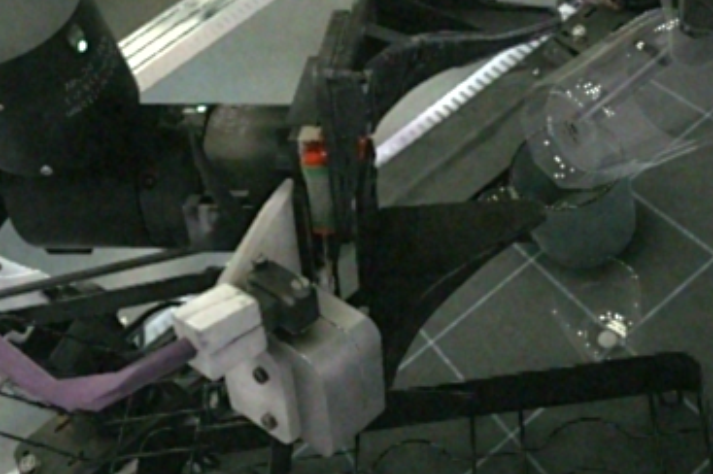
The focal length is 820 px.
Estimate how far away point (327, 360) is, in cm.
23.3
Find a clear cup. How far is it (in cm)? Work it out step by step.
Pixel: (622, 111)
Edge pixels: (599, 43), (658, 162)
Span in pixels = √((658 − 599)² + (162 − 43)²) = 133 px
True span ≈ 5.5 cm
Depth = focal length × true span / span in pixels = 820 × 5.5 / 133 = 33.9 cm
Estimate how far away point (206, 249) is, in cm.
30.0
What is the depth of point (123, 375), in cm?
21.0
